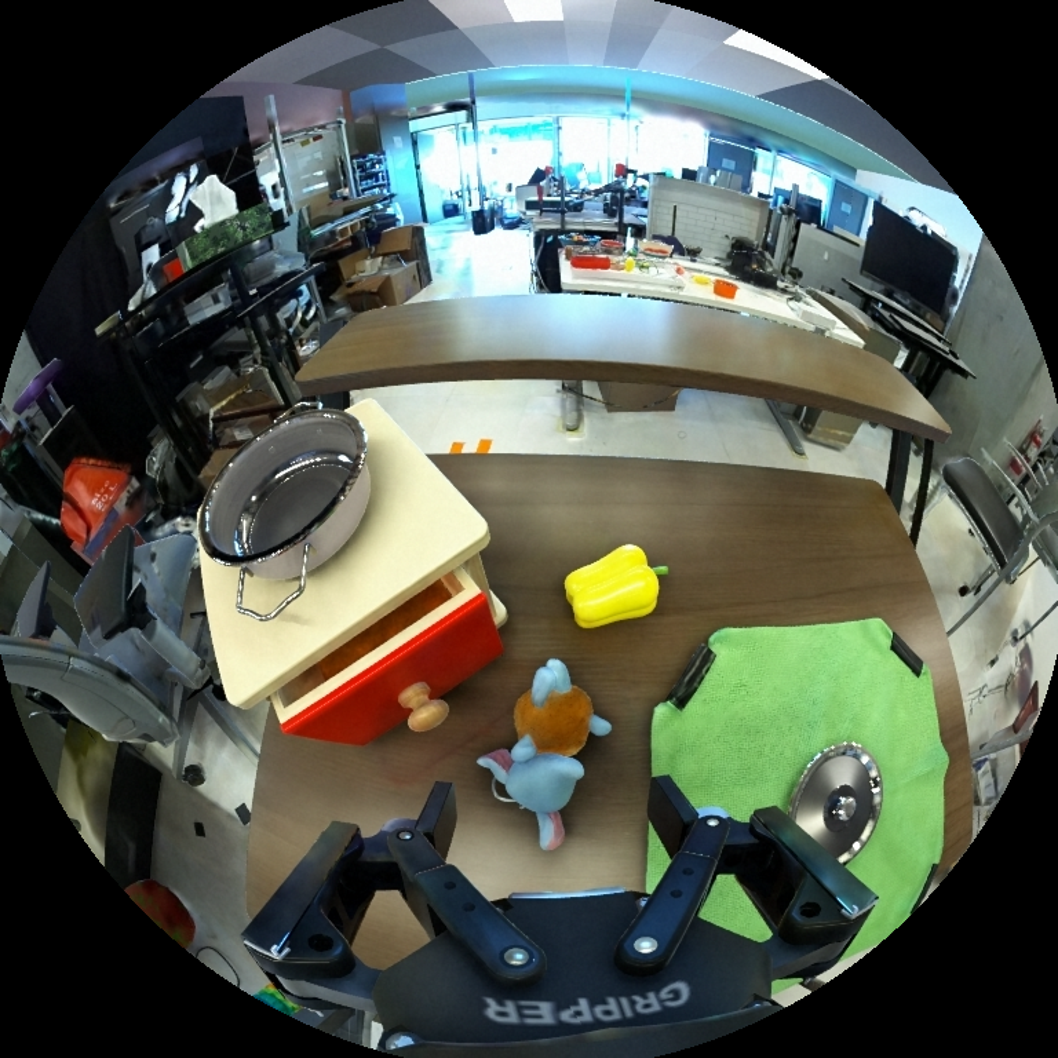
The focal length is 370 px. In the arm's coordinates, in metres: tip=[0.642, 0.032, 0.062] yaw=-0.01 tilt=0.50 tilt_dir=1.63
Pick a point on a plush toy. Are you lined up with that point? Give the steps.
Plush toy: pixel (540, 744)
Going straight down, the gripper lands at: (551, 787)
Error right in the picture ≈ -0.005 m
Error up in the picture ≈ 0.024 m
Picture right, in the arm's axes = (cos(yaw), sin(yaw)) = (cos(-0.01), sin(-0.01)) = (1.000, -0.010)
Picture up, in the arm's axes = (-sin(yaw), cos(yaw)) = (0.010, 1.000)
Move = error right × picture right + error up × picture up = -0.005 × (1.000, -0.010) + 0.024 × (0.010, 1.000) = (-0.005, 0.024) m
Target = tip + move = (0.642, 0.032) + (-0.005, 0.024) = (0.637, 0.056) m
Length of the move = √((-0.005)² + 0.024²) = 0.025 m
Lined up (within 0.02 m)? 0.025 ≥ 0.02, so no
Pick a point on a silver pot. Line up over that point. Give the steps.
Silver pot: pixel (258, 515)
Going straight down, the gripper lands at: (551, 787)
Error right in the picture ≈ -0.161 m
Error up in the picture ≈ 0.121 m
Picture right, in the arm's axes = (cos(yaw), sin(yaw)) = (cos(-0.01), sin(-0.01)) = (1.000, -0.010)
Picture up, in the arm's axes = (-sin(yaw), cos(yaw)) = (0.010, 1.000)
Move = error right × picture right + error up × picture up = -0.161 × (1.000, -0.010) + 0.121 × (0.010, 1.000) = (-0.160, 0.123) m
Target = tip + move = (0.642, 0.032) + (-0.160, 0.123) = (0.482, 0.155) m
Length of the move = √((-0.160)² + 0.123²) = 0.202 m
Lined up to begin with (within 0.02 m)? 0.202 ≥ 0.02, so no
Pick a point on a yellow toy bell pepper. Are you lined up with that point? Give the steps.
Yellow toy bell pepper: pixel (621, 572)
Going straight down, the gripper lands at: (551, 787)
Error right in the picture ≈ 0.048 m
Error up in the picture ≈ 0.124 m
Picture right, in the arm's axes = (cos(yaw), sin(yaw)) = (cos(-0.01), sin(-0.01)) = (1.000, -0.010)
Picture up, in the arm's axes = (-sin(yaw), cos(yaw)) = (0.010, 1.000)
Move = error right × picture right + error up × picture up = 0.048 × (1.000, -0.010) + 0.124 × (0.010, 1.000) = (0.049, 0.124) m
Target = tip + move = (0.642, 0.032) + (0.049, 0.124) = (0.691, 0.156) m
Length of the move = √(0.049² + 0.124²) = 0.133 m
Lined up (within 0.02 m)? 0.133 ≥ 0.02, so no
